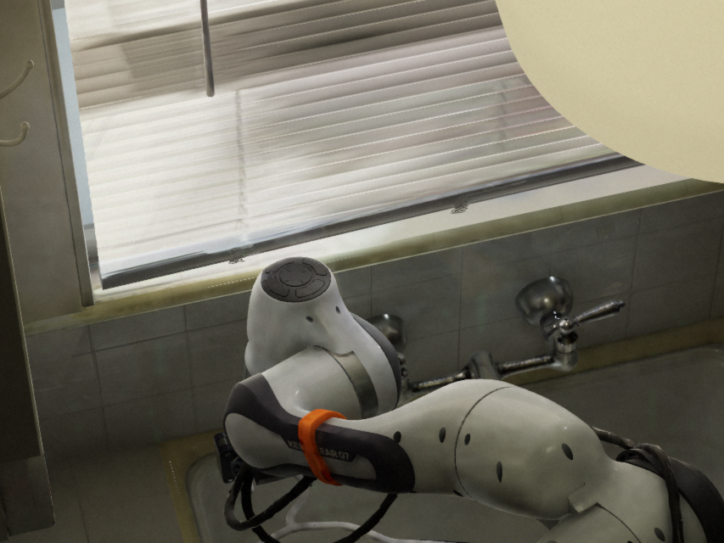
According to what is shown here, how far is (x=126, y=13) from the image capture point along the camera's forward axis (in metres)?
2.57

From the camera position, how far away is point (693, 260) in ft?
10.27

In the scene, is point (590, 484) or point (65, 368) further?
point (65, 368)

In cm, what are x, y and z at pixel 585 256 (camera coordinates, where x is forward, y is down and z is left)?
(306.8, -1.7, -26.3)

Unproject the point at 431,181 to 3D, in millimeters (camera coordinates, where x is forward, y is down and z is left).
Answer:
(2907, -100, -78)

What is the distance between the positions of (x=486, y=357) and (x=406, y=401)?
108 mm

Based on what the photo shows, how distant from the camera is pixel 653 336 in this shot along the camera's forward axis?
322.3 cm

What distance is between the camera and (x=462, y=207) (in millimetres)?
2948

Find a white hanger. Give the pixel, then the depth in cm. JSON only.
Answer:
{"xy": [291, 527], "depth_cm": 277.6}

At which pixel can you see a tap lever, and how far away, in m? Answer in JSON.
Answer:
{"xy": [612, 305], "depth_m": 3.003}

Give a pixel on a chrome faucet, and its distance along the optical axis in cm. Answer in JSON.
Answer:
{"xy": [535, 299], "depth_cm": 307.1}

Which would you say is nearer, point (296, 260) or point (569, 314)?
point (296, 260)

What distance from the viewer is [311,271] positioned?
255.7 centimetres

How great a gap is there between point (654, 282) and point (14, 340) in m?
1.01

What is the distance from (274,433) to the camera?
2.47 metres

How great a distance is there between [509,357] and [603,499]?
0.92 metres

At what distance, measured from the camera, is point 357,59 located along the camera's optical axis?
2.72 meters

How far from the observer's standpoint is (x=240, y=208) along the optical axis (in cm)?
285.4

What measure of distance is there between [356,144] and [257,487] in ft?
1.80

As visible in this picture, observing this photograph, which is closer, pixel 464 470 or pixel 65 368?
pixel 464 470
